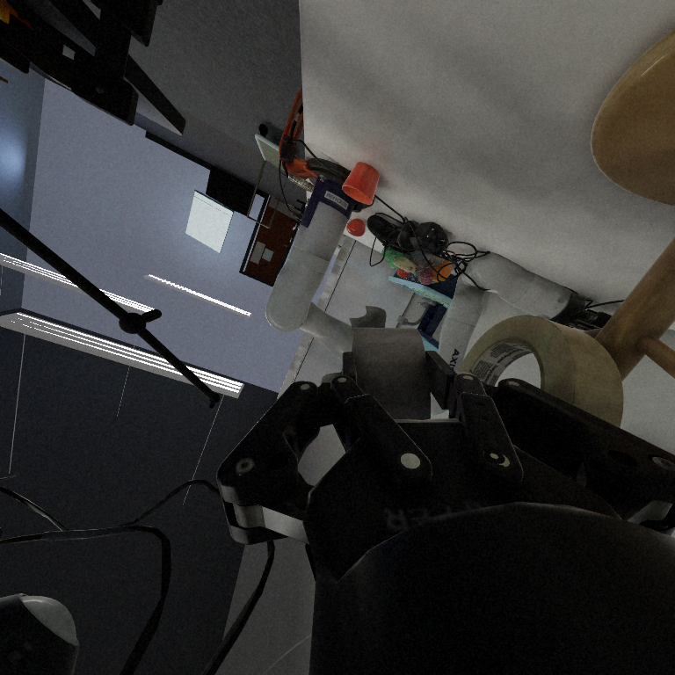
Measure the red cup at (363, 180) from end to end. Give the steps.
True size ≈ 6.4 cm
Edges: (354, 199), (371, 166)
Apparent size = √((371 - 354)² + (199 - 166)²) = 37 px
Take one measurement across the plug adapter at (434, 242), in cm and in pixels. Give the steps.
True size ≈ 7.5 cm
Edges: (427, 222), (439, 256)
Apparent size = √((439 - 427)² + (256 - 222)²) = 36 px
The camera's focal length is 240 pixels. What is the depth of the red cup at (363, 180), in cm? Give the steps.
Distance = focal length · true size / apparent size = 240 · 6.4 / 37 = 41.5 cm
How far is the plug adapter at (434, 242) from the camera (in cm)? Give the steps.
Distance = focal length · true size / apparent size = 240 · 7.5 / 36 = 50.0 cm
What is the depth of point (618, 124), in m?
0.151
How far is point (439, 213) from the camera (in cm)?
44.6
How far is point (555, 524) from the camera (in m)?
0.034
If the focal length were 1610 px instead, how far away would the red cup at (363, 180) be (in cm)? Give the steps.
Distance = focal length · true size / apparent size = 1610 · 6.4 / 37 = 278.5 cm
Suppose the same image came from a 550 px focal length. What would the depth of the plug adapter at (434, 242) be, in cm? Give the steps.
Distance = focal length · true size / apparent size = 550 · 7.5 / 36 = 114.6 cm
